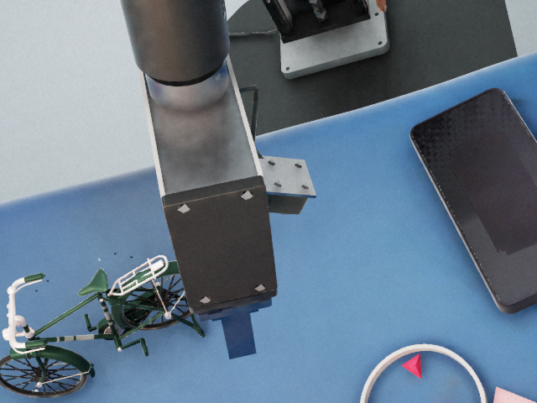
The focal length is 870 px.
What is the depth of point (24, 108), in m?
2.08
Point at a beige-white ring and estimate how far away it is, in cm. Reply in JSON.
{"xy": [441, 350], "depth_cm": 56.5}
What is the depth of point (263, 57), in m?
1.40
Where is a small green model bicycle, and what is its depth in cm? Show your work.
Position in the image: (118, 322)
Edge pixels: (10, 349), (175, 285)
Size in the image = √((175 − 10)² + (349 − 285)²) = 177 px
Actual size ≈ 12.6 cm
Depth = focal length × actual size ÷ size in the image = 870 × 12.6 ÷ 177 = 61.9 cm
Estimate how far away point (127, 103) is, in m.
1.96
